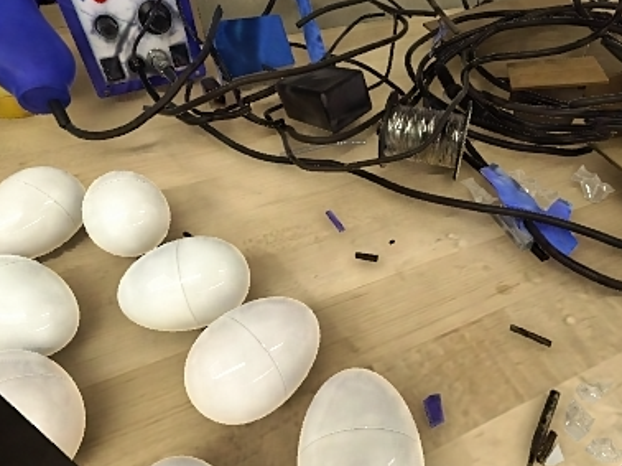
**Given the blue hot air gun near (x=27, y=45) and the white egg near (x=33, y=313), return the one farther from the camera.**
the blue hot air gun

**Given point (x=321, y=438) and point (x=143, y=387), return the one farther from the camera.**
point (x=143, y=387)

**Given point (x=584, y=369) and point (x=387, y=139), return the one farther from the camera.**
point (x=387, y=139)

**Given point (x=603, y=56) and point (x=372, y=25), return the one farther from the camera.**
point (x=372, y=25)

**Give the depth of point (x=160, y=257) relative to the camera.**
20.9 cm

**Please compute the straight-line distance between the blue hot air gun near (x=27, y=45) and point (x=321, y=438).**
33.2 cm

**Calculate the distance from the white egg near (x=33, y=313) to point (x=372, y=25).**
49.9 cm

